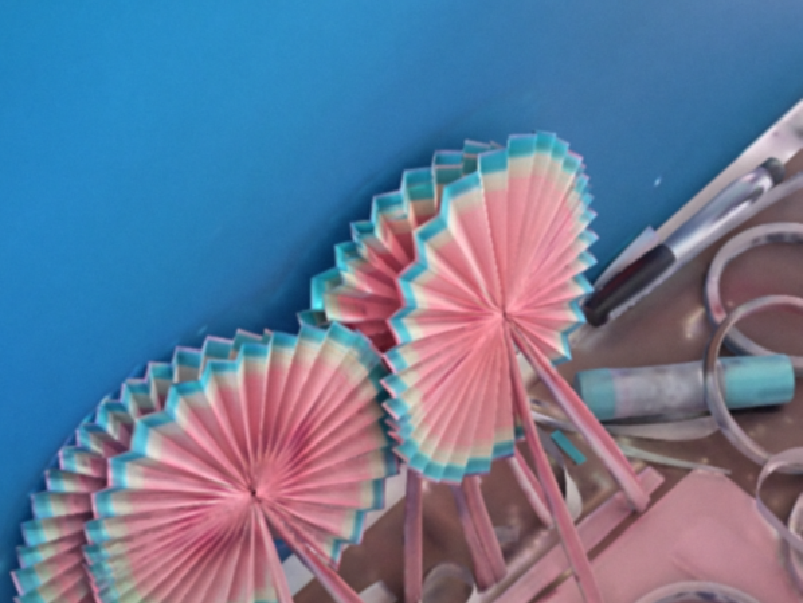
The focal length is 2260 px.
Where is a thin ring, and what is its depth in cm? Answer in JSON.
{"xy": [721, 412], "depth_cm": 111.5}
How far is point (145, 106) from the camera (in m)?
0.71
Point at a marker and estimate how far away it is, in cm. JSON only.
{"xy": [728, 198], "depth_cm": 119.3}
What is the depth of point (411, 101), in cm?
85.7
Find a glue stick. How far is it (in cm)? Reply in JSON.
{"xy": [684, 382], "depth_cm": 112.6}
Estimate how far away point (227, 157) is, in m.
0.77
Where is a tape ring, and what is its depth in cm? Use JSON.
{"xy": [711, 286], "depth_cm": 117.3}
